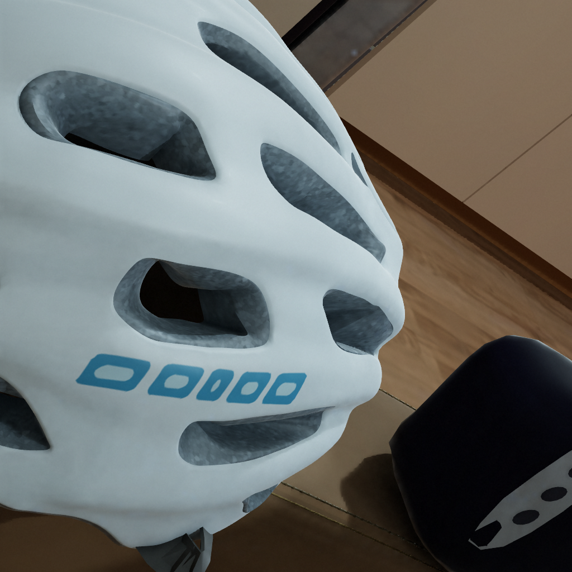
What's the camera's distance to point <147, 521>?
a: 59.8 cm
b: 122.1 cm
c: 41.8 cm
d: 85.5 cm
c
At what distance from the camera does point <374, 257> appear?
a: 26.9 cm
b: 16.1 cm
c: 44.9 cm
c
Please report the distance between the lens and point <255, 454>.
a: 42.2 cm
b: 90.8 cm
a
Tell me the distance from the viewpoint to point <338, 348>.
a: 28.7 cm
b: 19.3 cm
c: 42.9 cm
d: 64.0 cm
c
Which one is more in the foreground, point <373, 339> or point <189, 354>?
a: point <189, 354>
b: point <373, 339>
a
